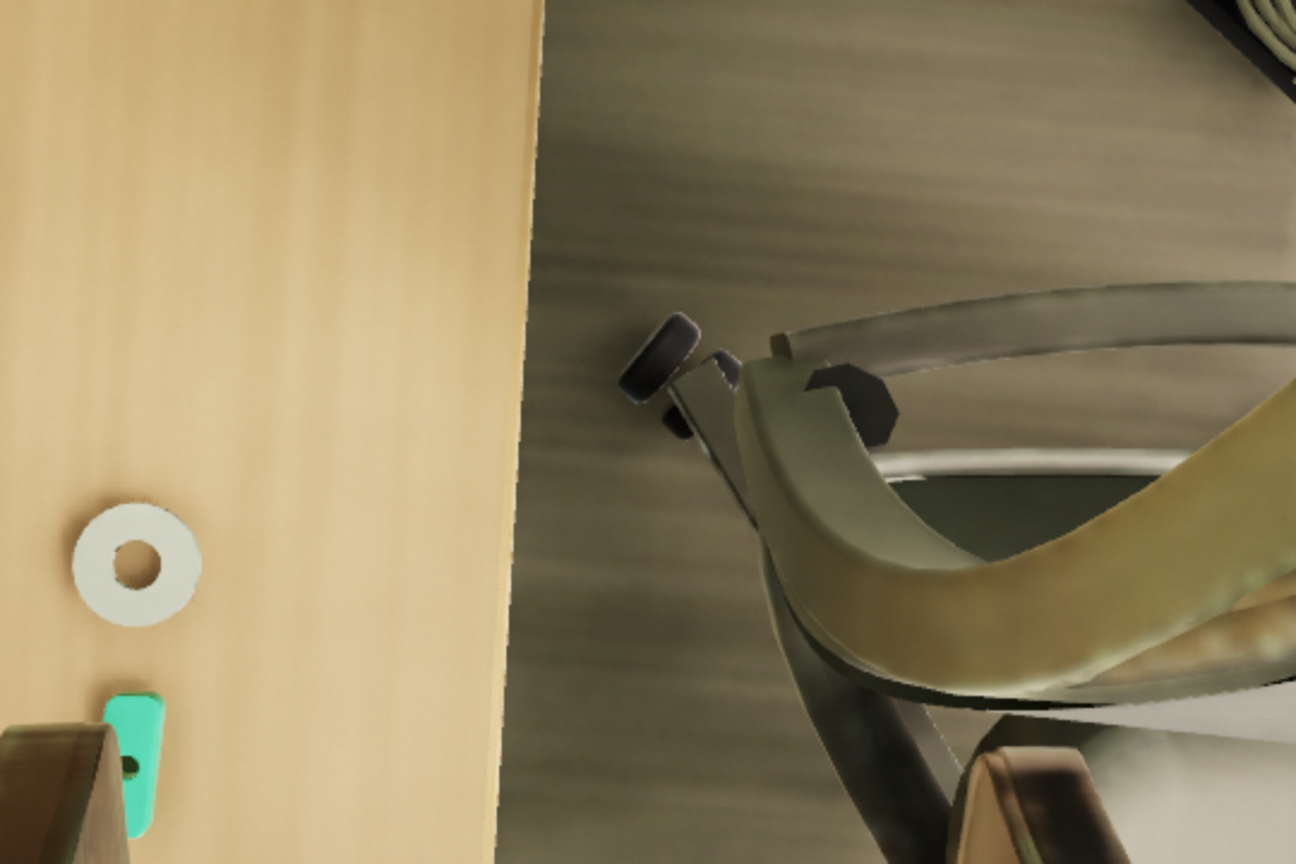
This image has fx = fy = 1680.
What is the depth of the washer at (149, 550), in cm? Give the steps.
Real size: about 2.0 cm
Edges: (91, 609), (182, 518)
Size in the image = sqrt((182 - 91)^2 + (609 - 518)^2) = 129 px
Distance from the camera = focal length * real size / size in the image = 1680 * 2.0 / 129 = 26.0 cm
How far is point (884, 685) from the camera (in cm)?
33.2
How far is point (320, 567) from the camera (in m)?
0.272
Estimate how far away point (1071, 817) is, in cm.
10.3
